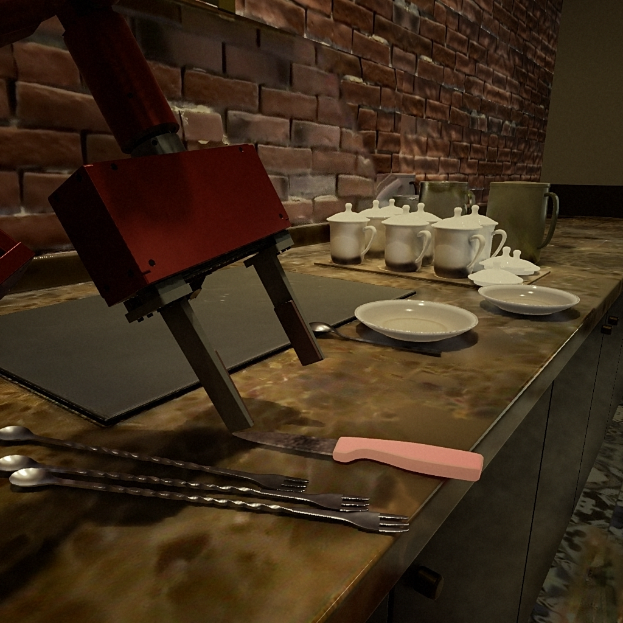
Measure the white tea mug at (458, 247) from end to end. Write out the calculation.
Actual size ~ 9.8 cm
Opposite edges: (458, 279), (459, 229)
Size in the image = sqrt((459 - 458)**2 + (279 - 229)**2) = 50 px
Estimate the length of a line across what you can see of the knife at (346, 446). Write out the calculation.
Actual size ~ 18.1 cm
Opposite edges: (240, 431), (482, 467)
Size in the image = sqrt((482 - 240)**2 + (467 - 431)**2) = 245 px
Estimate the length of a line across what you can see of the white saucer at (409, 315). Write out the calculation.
Actual size ~ 15.1 cm
Opposite edges: (357, 318), (476, 323)
Size in the image = sqrt((476 - 357)**2 + (323 - 318)**2) = 119 px
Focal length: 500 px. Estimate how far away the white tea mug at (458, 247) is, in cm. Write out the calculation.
Distance from the camera = focal length * actual size / size in the image = 500 * 9.8 / 50 = 98.0 cm
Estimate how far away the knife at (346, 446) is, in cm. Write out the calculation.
Distance from the camera = focal length * actual size / size in the image = 500 * 18.1 / 245 = 36.9 cm
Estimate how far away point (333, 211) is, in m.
1.568
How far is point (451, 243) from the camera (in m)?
0.959
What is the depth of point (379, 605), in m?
0.397
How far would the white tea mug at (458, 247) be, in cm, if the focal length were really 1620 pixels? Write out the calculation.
Distance from the camera = focal length * actual size / size in the image = 1620 * 9.8 / 50 = 317.5 cm
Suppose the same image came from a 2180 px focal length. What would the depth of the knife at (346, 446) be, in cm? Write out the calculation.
Distance from the camera = focal length * actual size / size in the image = 2180 * 18.1 / 245 = 161.1 cm
